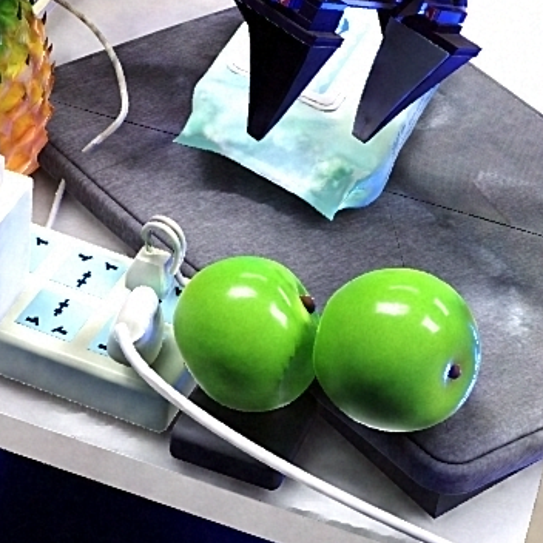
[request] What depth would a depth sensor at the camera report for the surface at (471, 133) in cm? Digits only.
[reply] 124.7
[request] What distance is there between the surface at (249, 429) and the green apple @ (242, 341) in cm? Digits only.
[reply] 6.0
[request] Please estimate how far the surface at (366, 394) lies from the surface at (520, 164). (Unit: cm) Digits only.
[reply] 30.0
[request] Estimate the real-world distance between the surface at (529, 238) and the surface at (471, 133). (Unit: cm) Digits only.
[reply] 10.5
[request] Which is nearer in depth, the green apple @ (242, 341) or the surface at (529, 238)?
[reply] green apple @ (242, 341)
